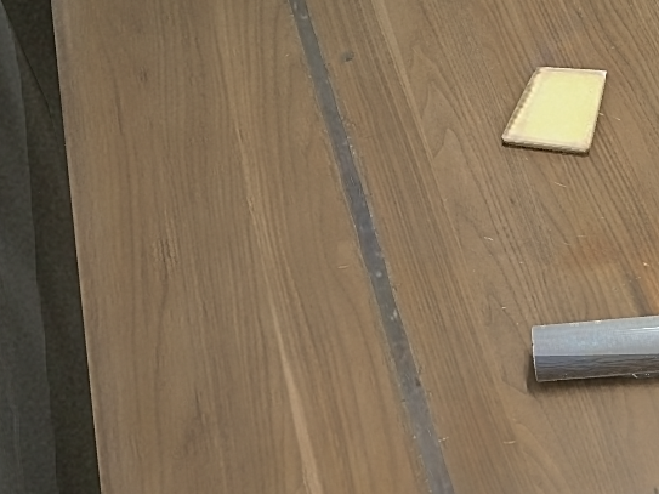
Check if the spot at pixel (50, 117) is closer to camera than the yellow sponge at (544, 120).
nope
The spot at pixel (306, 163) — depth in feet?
5.5
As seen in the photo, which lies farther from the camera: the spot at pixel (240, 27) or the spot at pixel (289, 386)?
spot at pixel (240, 27)
